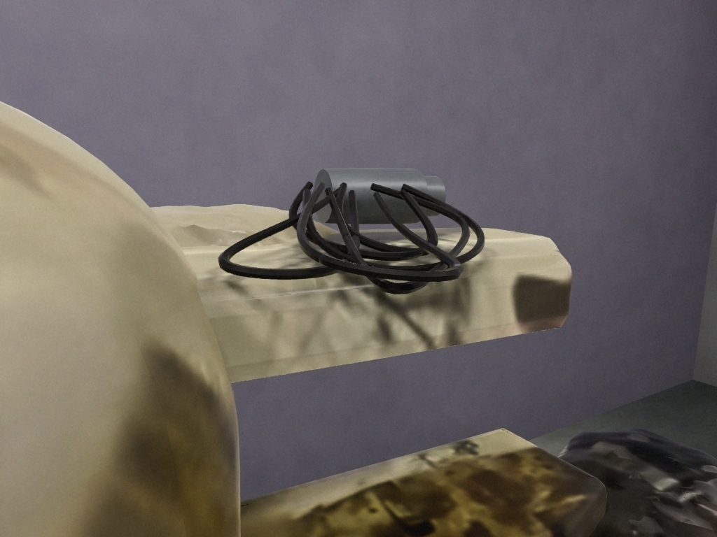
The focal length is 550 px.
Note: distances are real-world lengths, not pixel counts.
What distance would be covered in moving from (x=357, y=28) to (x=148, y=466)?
153.8 centimetres

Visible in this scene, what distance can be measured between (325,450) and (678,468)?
1465 millimetres

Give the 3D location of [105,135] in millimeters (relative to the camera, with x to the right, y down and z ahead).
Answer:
(-542, -284, 1182)

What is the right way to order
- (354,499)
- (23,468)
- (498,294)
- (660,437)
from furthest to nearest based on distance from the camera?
1. (660,437)
2. (354,499)
3. (498,294)
4. (23,468)

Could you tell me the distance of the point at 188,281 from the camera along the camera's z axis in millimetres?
131

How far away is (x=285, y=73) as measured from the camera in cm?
138.3

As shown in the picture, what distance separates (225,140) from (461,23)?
0.833m

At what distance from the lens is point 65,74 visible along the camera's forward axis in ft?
3.689

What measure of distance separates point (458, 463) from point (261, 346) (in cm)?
14.9

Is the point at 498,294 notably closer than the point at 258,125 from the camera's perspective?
Yes

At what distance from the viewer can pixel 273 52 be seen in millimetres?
1358

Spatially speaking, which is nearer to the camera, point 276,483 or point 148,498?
point 148,498

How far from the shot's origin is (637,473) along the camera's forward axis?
261mm

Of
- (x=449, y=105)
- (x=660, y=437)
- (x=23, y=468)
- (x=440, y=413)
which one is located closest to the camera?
(x=23, y=468)

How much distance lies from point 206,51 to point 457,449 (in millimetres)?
1228

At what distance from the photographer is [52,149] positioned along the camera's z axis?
109 millimetres

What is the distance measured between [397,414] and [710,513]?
1.572 m

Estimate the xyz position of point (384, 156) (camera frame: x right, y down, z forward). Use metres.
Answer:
(0.075, -0.323, 1.589)

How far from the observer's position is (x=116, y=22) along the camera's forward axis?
1.160 m

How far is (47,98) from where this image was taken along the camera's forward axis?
1114mm

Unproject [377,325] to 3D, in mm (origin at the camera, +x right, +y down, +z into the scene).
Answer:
(5, 17, 160)

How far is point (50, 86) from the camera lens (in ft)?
3.654

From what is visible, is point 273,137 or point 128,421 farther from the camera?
point 273,137
